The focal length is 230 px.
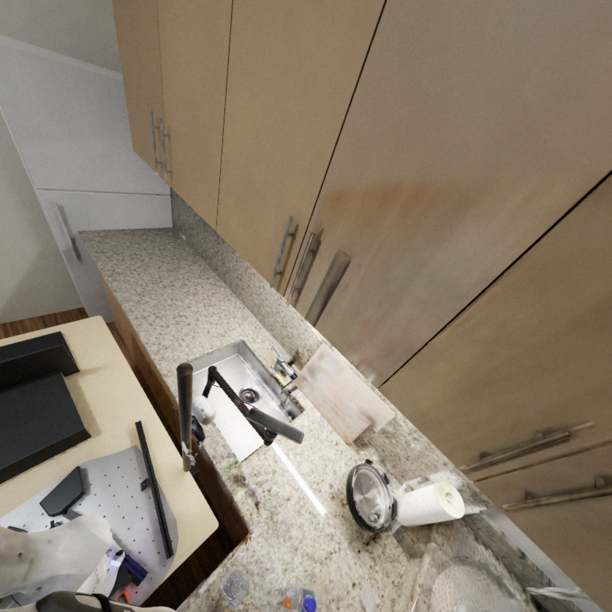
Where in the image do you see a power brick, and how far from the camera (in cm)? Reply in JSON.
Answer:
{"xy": [72, 485], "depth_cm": 66.5}

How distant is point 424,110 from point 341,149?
16.7 cm

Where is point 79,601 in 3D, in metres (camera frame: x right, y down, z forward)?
(-0.298, 0.389, 0.246)

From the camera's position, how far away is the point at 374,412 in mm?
1012

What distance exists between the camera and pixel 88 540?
0.386 m

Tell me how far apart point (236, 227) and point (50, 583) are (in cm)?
96.3

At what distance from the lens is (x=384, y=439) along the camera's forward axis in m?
1.047

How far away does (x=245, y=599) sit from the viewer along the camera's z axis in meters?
0.591

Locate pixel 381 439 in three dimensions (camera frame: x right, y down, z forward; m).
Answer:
(0.357, 0.657, 1.058)

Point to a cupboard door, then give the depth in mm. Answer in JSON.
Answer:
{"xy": [302, 13], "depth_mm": 548}

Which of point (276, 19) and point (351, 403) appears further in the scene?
point (351, 403)

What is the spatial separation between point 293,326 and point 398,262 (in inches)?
33.55

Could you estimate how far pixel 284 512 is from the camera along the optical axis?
0.788 m

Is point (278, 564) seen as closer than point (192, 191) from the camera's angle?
Yes

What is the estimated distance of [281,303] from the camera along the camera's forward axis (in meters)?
1.319

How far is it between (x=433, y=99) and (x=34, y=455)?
54.85 inches

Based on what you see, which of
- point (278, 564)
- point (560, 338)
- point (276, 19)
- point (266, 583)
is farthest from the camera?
point (278, 564)

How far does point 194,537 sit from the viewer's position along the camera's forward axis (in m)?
0.691

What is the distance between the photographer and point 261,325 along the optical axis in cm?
150.7
